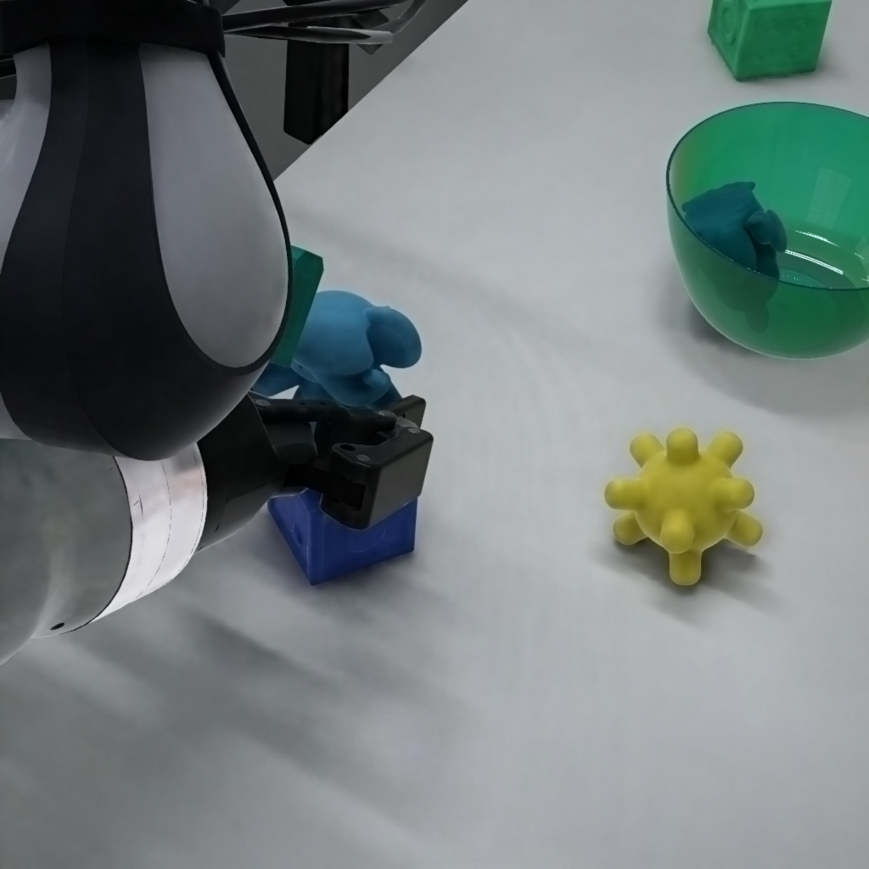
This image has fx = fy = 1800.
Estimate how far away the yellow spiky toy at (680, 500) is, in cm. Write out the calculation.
Actual size: about 6.8 cm
Edges: (666, 441), (700, 577)
Apparent size = sqrt((700 - 666)^2 + (577 - 441)^2) = 140 px
Distance from the camera = focal length * actual size / apparent size = 1800 * 6.8 / 140 = 87.4 cm
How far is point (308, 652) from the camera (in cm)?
81.3
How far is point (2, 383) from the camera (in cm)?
47.2
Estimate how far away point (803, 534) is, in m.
0.875
